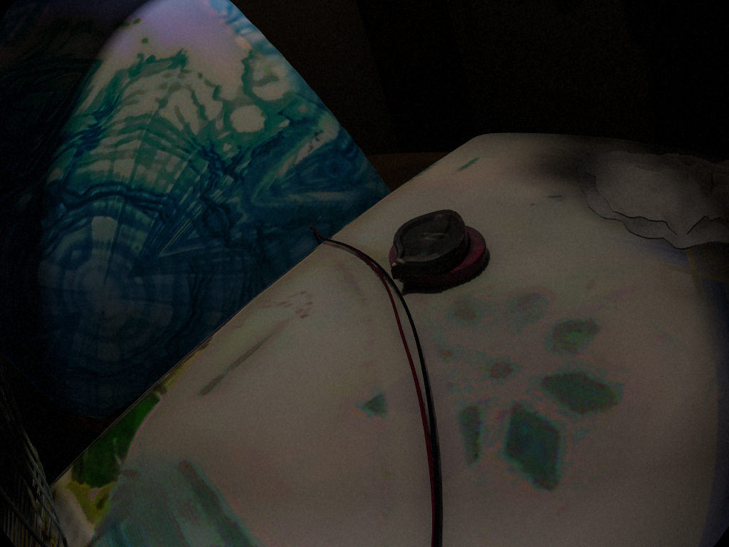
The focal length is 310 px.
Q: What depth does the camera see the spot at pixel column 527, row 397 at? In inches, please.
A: 3.1in or so.
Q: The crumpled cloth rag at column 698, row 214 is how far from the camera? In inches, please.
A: Roughly 3.5in from the viewpoint.
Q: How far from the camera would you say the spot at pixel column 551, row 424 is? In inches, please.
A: The camera is 2.7in from the spot at pixel column 551, row 424.
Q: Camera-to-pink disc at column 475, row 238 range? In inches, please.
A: The depth is 5.7in.
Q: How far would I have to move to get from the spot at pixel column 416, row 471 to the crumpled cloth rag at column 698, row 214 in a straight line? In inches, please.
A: Just about 7.3in.
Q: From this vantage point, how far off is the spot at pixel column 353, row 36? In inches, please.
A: Roughly 50.5in.
